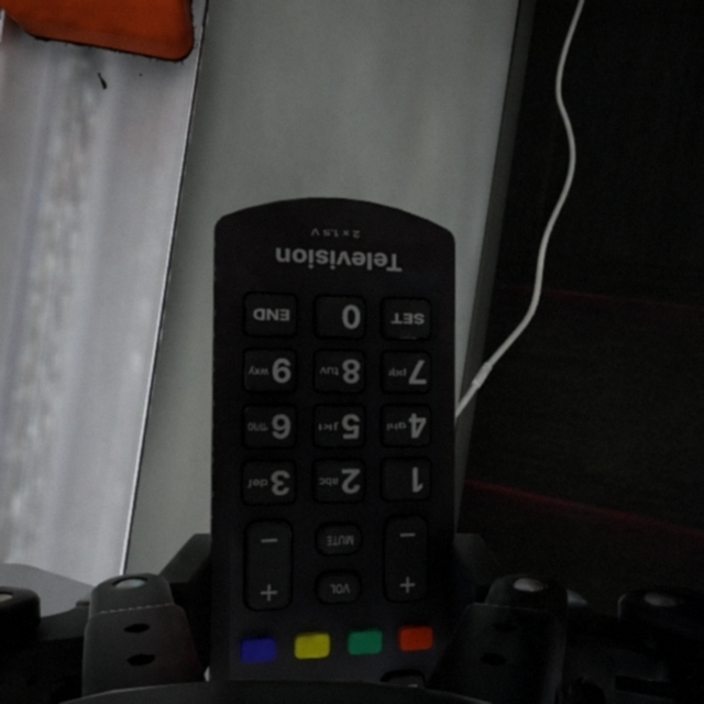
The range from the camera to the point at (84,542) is 0.24 metres.
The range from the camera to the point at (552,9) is 1.09 metres.
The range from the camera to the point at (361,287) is 0.15 metres.
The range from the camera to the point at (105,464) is 0.24 metres.
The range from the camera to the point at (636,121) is 1.05 metres.
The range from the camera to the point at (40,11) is 0.21 metres.
